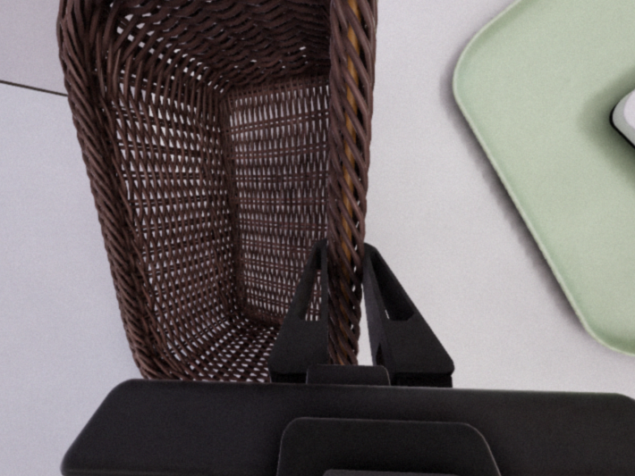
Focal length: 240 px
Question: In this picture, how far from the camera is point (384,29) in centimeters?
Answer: 21.6

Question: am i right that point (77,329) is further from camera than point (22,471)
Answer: Yes.

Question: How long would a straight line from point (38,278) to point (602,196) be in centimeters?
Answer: 46.3

